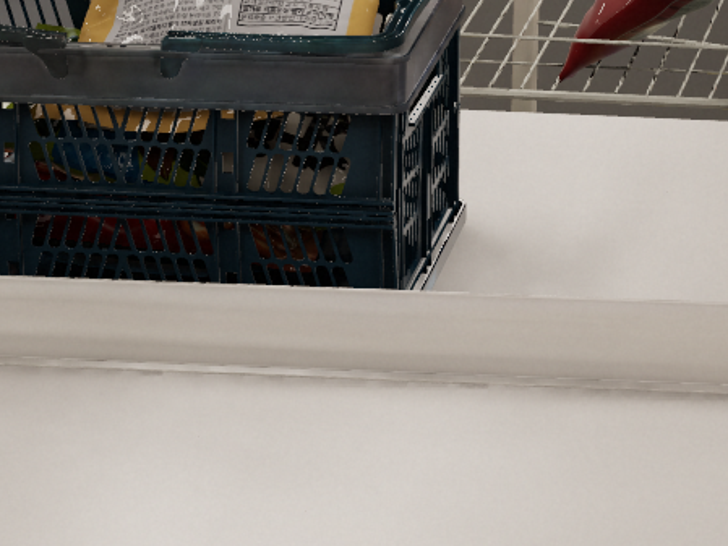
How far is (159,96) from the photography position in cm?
242.4

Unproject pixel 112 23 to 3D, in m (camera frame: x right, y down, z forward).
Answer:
(-0.132, -0.131, 2.501)

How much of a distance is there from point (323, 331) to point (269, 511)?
7.19 inches

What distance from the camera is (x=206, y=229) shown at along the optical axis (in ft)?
8.048

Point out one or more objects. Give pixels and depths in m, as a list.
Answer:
- dark blue crate [406, 188]: 2.477 m
- white divider strip [57, 329]: 2.430 m

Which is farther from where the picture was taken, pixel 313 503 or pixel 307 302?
pixel 307 302

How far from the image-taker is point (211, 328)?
241.7 centimetres

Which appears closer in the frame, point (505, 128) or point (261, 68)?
point (261, 68)

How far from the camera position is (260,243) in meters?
2.486

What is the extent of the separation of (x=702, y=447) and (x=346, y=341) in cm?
20.4

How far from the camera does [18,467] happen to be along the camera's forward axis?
2303 mm

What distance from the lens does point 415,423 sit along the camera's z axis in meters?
2.350

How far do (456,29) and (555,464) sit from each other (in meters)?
0.366

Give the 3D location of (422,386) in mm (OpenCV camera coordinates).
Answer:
(29, 57, 2397)

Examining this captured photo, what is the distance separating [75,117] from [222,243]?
10.1 centimetres

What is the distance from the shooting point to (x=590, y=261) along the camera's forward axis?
8.426ft

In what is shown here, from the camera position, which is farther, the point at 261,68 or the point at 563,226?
the point at 563,226

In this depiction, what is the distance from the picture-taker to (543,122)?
279.7cm
